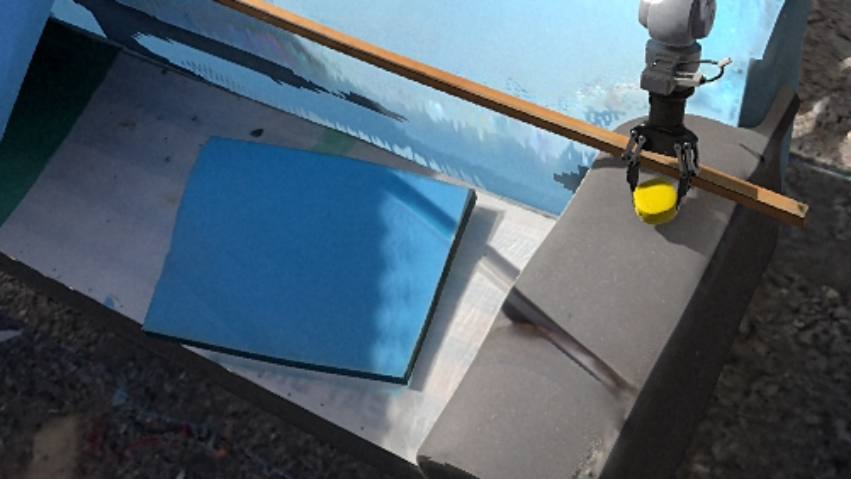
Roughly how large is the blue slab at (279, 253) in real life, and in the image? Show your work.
Actual size ≈ 54.7 cm
Endpoints: (171, 229), (443, 290)
Size in the image = √((443 - 171)² + (290 - 229)²) = 279 px
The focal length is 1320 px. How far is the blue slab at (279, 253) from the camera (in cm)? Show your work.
Distance from the camera = focal length × actual size / size in the image = 1320 × 54.7 / 279 = 258.8 cm
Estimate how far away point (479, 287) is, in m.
2.384
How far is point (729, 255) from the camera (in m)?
2.114
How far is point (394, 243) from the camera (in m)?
2.415
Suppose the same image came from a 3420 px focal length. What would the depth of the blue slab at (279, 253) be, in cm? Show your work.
Distance from the camera = focal length × actual size / size in the image = 3420 × 54.7 / 279 = 670.5 cm
